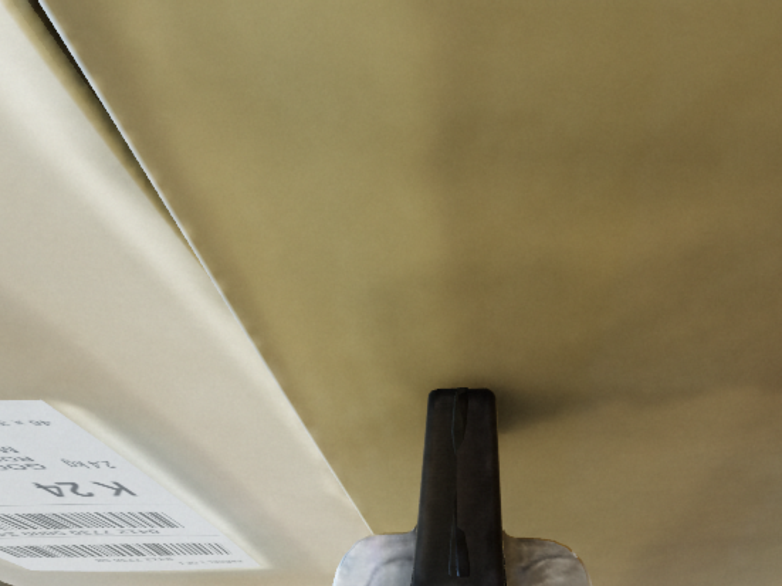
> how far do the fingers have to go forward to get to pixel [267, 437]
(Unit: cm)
Around 1.2 centimetres.
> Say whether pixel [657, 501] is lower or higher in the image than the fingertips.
Lower.
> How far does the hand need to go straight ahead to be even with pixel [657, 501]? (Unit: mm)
Around 14 millimetres.
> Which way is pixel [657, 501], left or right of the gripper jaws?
Right.
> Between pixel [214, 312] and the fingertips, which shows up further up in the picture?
Pixel [214, 312].
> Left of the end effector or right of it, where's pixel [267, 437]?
Left.
